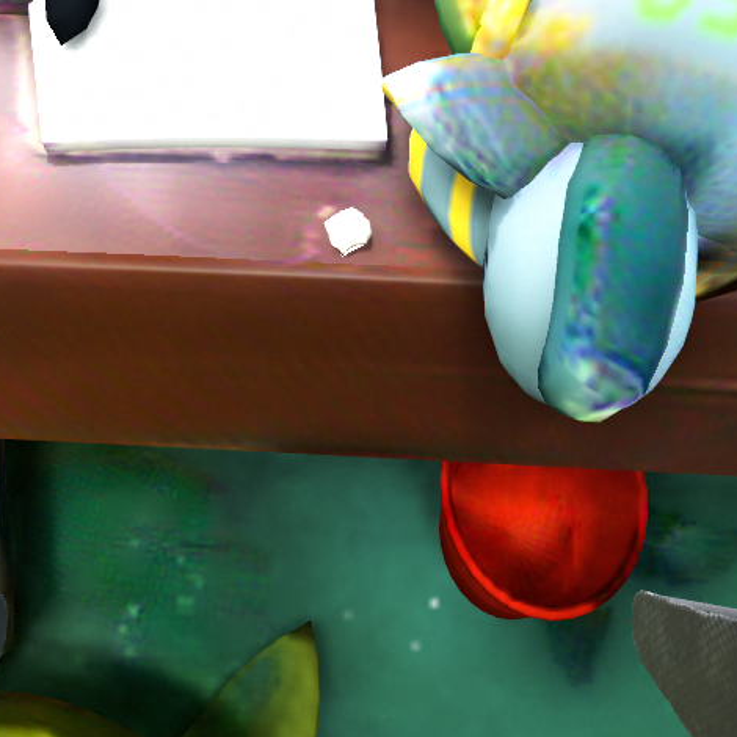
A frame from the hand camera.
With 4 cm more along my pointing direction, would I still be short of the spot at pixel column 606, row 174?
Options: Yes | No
Yes
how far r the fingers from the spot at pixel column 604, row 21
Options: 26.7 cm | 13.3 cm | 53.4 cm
13.3 cm
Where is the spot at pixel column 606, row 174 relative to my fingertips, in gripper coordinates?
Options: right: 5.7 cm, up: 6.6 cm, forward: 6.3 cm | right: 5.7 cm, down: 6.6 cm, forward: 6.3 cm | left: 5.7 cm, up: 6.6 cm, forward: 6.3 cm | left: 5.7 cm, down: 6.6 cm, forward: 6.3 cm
right: 5.7 cm, up: 6.6 cm, forward: 6.3 cm
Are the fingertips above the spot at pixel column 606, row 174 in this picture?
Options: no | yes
no
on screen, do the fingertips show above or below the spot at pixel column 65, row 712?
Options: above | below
above
